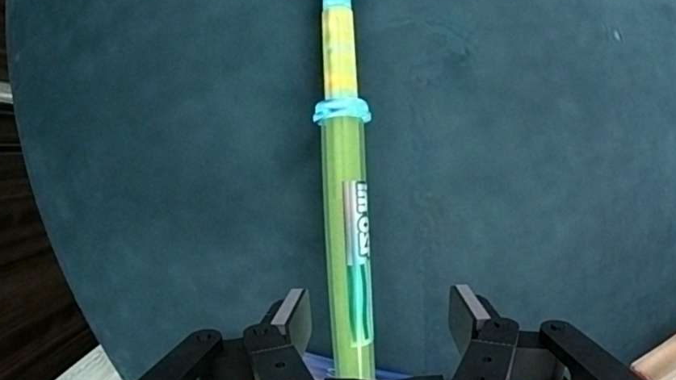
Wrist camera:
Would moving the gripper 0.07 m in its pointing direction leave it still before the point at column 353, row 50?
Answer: no
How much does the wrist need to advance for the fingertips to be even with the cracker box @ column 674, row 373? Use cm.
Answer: It's 4 cm.
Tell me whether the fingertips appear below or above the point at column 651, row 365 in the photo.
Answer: In the photo, the fingertips are above the point at column 651, row 365.
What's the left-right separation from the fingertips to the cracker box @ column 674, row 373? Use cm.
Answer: 26 cm to the right, more or less.
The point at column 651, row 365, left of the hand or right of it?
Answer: That's right.
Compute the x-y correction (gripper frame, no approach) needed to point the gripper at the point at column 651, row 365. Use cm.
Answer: It's 25 cm to the right and 10 cm down.
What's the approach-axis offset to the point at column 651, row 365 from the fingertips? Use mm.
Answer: 63 mm.
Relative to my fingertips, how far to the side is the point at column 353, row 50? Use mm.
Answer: Probably 13 mm to the left.
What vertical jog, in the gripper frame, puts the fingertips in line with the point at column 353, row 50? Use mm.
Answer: The up/down offset of the point at column 353, row 50 from the tool axis, in the tool frame, is 123 mm up.
